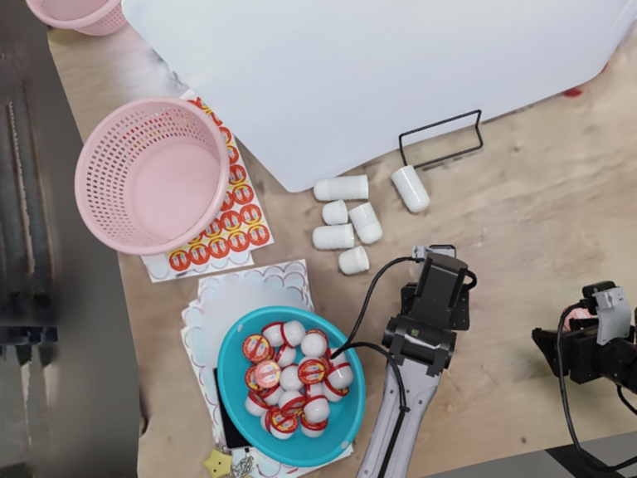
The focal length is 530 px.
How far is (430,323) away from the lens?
69.2 centimetres

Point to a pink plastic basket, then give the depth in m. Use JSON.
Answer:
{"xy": [192, 187], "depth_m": 1.098}

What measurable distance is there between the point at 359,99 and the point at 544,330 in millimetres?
435

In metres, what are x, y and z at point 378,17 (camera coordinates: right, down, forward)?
(0.071, -0.259, 0.624)

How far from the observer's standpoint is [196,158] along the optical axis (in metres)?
1.108

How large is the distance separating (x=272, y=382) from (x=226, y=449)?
0.573ft

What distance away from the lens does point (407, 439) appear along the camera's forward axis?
0.578m

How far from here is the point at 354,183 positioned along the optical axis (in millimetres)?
994

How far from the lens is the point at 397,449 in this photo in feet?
1.870

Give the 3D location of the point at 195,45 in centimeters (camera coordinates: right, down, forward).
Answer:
(-12.7, -20.0, 54.8)

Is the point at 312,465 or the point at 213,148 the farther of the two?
the point at 213,148

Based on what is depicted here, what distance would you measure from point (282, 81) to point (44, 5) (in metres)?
0.800

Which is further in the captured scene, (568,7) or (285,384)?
(285,384)

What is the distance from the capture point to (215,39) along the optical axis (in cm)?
55.1

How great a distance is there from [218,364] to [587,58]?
0.816 metres

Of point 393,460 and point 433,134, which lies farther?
point 433,134

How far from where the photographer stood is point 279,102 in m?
0.714

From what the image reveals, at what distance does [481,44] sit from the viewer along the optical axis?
2.432 ft
